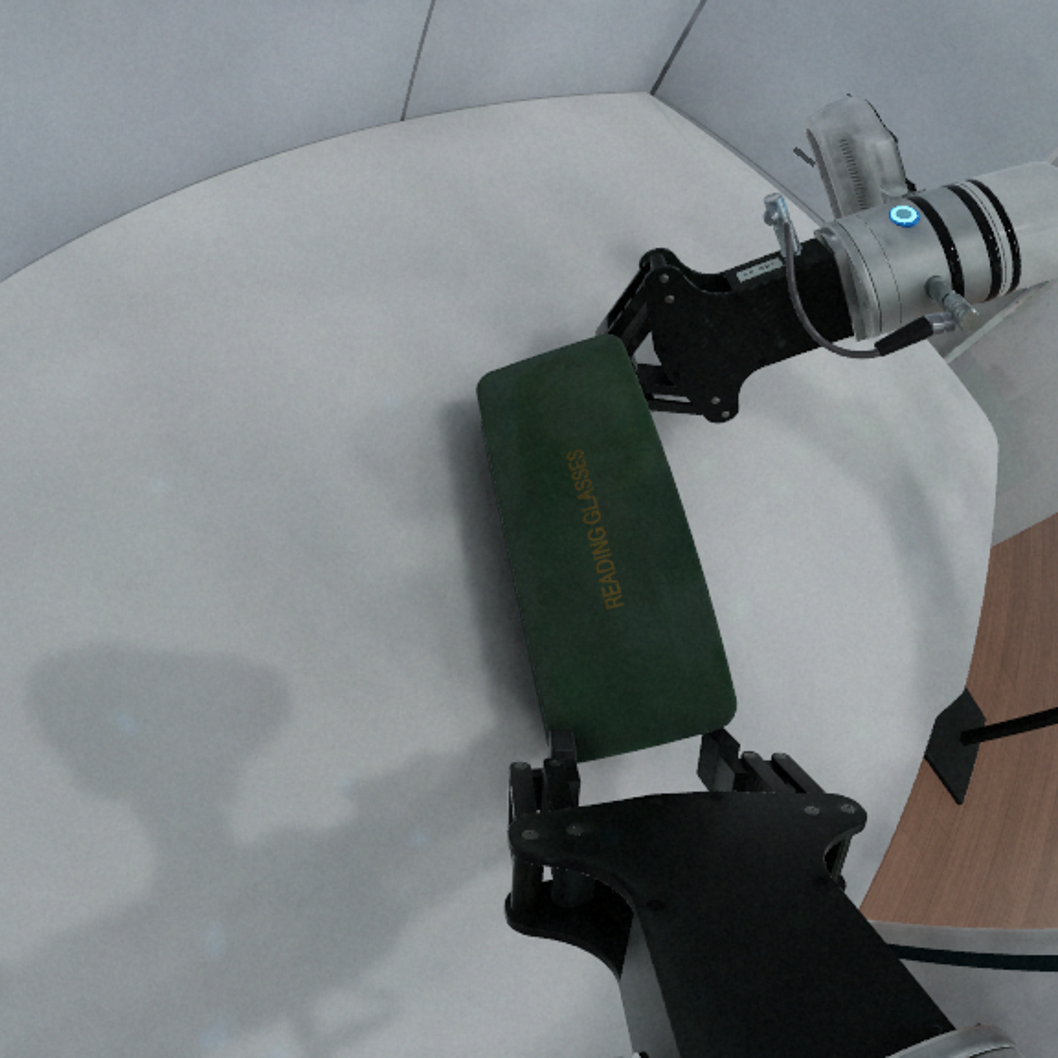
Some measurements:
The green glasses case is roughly 2.6 inches across.
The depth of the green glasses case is 7.8 inches.
